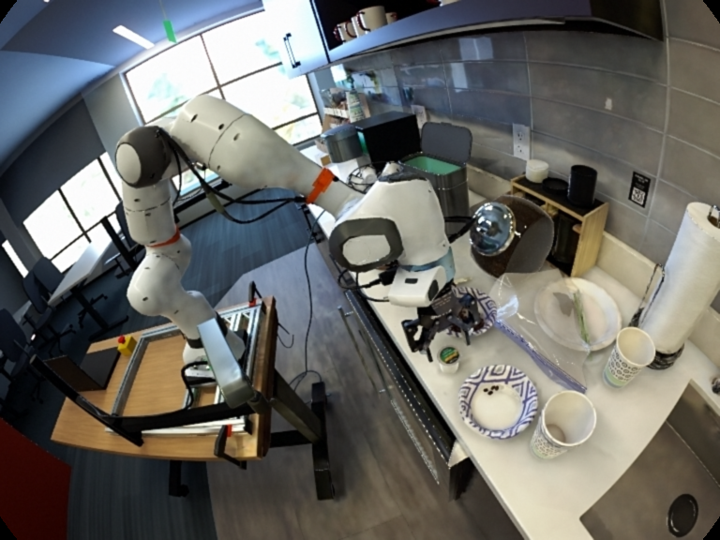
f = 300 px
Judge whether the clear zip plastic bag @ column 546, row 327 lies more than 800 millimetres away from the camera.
No
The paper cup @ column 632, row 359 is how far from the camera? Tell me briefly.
Depth: 407 millimetres.
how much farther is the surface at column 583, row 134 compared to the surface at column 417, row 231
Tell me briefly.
About 142 millimetres.
